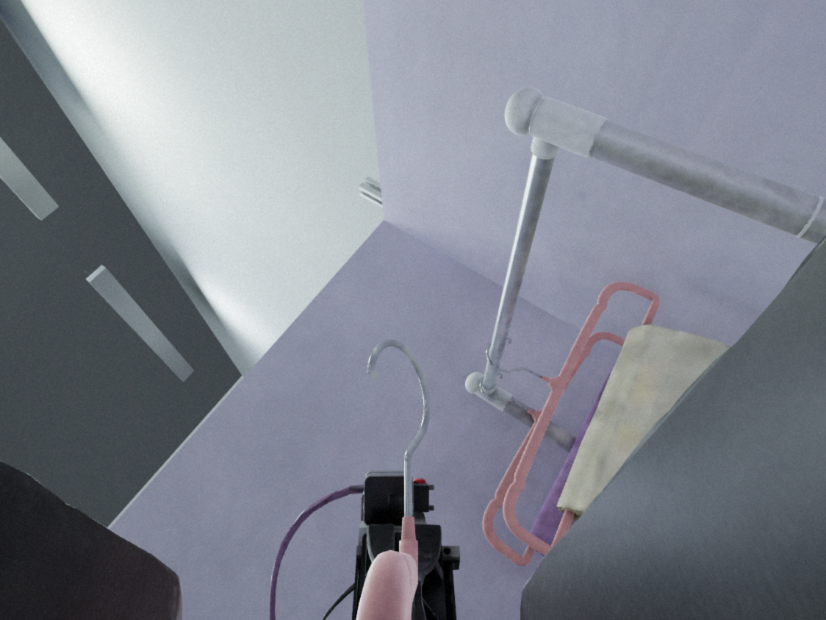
Q: how far to strafe and how far to raise or lower to aim at point (x=623, y=144)
[A] 14 centimetres to the right, then 10 centimetres up
[B] 14 centimetres to the left, then 10 centimetres up
[C] 14 centimetres to the left, then 10 centimetres down
[D] 14 centimetres to the right, then 10 centimetres down
A: [A] 14 centimetres to the right, then 10 centimetres up
Q: How far apart sideways are the gripper tips and point (x=542, y=132), and in what direction?
[A] 9 centimetres to the right
[B] 9 centimetres to the left
A: [A] 9 centimetres to the right
Q: From the wrist camera view, is point (x=532, y=144) on the gripper's left side?
[A] Yes
[B] No
A: [B] No
Q: Give the along-axis distance from the fingertip plane to point (x=542, y=132).
[A] 31 centimetres
[B] 54 centimetres
A: [A] 31 centimetres
Q: What is the distance between the camera and point (x=532, y=144)?
[A] 74 centimetres
[B] 138 centimetres
[C] 39 centimetres
[D] 259 centimetres
A: [C] 39 centimetres
Q: Does the hand have to go higher or lower in its camera image to point at point (x=532, y=144)?
[A] down
[B] up
A: [B] up
